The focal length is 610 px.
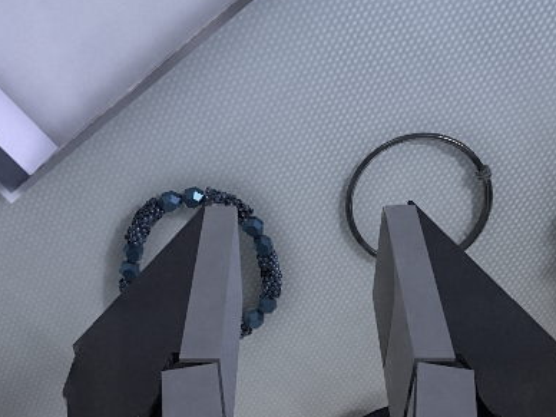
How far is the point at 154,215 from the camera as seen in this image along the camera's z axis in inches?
8.20

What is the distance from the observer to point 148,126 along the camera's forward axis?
0.204 metres

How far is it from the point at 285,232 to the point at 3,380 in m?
0.126

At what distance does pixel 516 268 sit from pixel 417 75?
8.4 cm

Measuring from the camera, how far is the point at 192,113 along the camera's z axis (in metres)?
0.203

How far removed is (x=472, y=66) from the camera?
19.8 cm

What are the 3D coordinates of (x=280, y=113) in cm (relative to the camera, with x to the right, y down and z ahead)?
(0.1, -3.1, 20.3)

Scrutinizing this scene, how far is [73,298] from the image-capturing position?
9.02 inches

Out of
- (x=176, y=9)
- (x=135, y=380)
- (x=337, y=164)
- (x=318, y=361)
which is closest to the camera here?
(x=135, y=380)

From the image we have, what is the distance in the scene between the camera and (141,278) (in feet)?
0.346

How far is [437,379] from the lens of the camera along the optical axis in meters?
0.088

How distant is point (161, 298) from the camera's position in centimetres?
10.2

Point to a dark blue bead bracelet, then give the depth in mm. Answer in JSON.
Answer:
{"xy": [250, 323], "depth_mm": 225}

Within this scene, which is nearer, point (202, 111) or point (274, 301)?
point (202, 111)

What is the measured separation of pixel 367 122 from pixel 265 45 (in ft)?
0.140

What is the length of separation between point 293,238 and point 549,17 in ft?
0.368

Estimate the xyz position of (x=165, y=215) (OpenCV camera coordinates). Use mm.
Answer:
(-40, 2, 217)
